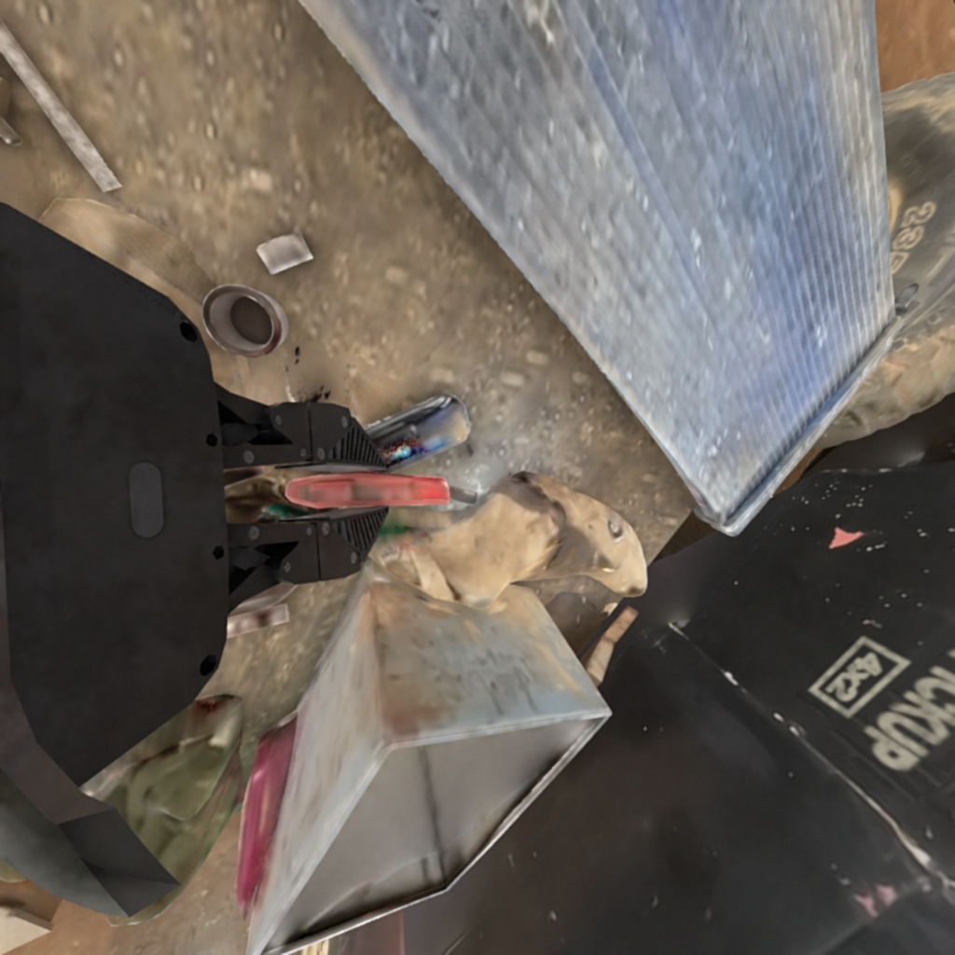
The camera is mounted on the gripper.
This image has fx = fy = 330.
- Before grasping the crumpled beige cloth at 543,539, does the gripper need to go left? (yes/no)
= no
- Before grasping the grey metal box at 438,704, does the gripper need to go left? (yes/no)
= no
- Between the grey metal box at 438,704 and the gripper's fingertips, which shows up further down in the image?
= the grey metal box at 438,704
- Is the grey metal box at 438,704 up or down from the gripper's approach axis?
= down
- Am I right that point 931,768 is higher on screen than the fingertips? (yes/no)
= no
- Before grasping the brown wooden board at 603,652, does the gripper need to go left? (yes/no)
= no
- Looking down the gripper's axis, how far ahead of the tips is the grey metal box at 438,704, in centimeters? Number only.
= 1.7
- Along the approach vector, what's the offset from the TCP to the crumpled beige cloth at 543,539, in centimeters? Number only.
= 13.8
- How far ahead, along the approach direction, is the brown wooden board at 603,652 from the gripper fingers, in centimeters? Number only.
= 16.9
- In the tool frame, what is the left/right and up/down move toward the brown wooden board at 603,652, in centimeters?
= 18.8 right, 17.9 down
